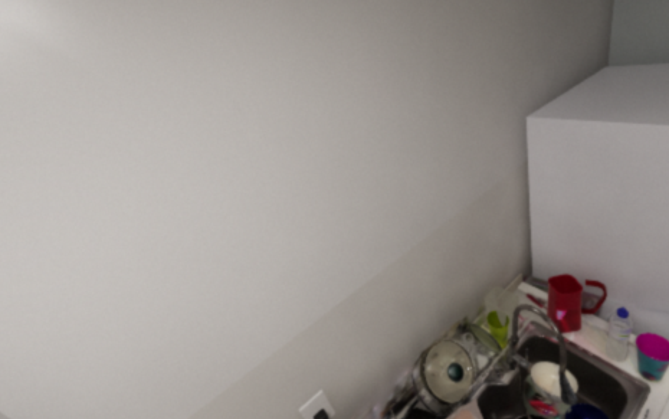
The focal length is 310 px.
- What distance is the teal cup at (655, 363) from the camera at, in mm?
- It's about 853 mm away.
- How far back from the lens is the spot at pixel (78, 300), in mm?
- Roughly 572 mm.
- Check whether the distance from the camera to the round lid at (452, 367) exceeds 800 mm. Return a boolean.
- True
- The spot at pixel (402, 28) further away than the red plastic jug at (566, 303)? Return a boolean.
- False
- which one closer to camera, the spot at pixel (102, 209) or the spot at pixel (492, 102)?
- the spot at pixel (102, 209)
